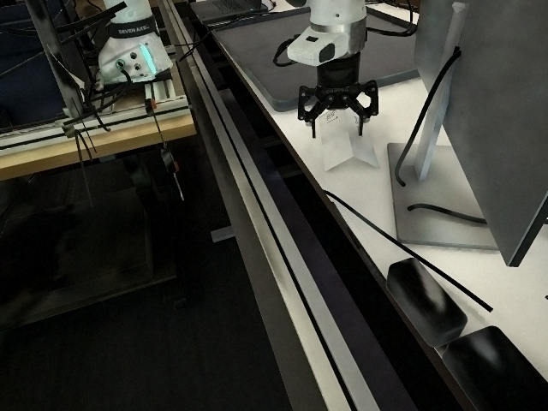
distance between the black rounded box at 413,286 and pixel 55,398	1250 mm.
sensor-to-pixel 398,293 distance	390 mm.
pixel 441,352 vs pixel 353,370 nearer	Pixel 441,352.
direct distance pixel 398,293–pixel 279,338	262 mm.
